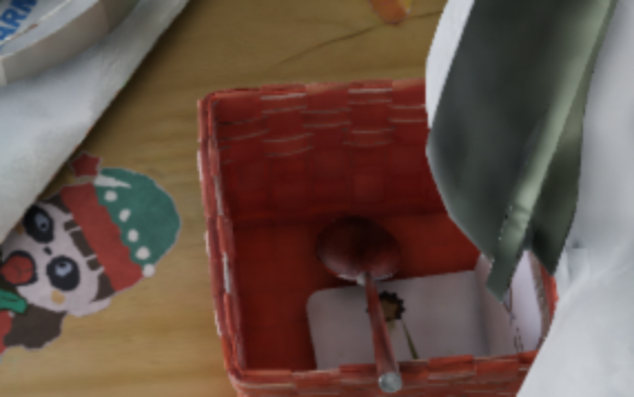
Give the depth of the silver spoon located at (373,245) relative to the camera.
(1) 1.48 metres (2) 0.73 metres
(1) 1.48 metres
does the spot at (182,322) exceed 3 metres in distance from the camera
(1) No (2) Yes
(1) No
I want to know how far the spot at (267,32) is from the camera.
(1) 0.90 metres (2) 1.54 metres
(2) 1.54 metres
For my depth test, please say which of the spot at (570,229) and the spot at (74,34) is the farther object.
(1) the spot at (570,229) (2) the spot at (74,34)
(2) the spot at (74,34)
For the spot at (537,220) and the spot at (180,120), whose distance to the camera is larger?
(1) the spot at (180,120) (2) the spot at (537,220)
(1) the spot at (180,120)
In this picture, how far from the camera is the spot at (415,200)?
(1) 0.99 metres (2) 1.49 metres
(2) 1.49 metres
